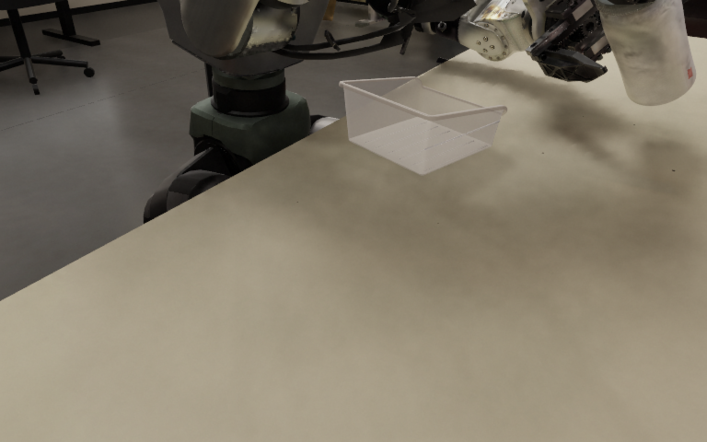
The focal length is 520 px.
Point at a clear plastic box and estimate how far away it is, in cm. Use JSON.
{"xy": [408, 133], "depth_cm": 37.7}
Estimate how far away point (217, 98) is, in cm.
60.1
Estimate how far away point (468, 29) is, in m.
0.595
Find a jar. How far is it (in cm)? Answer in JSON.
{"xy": [654, 33], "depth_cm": 36.9}
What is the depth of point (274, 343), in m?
0.238
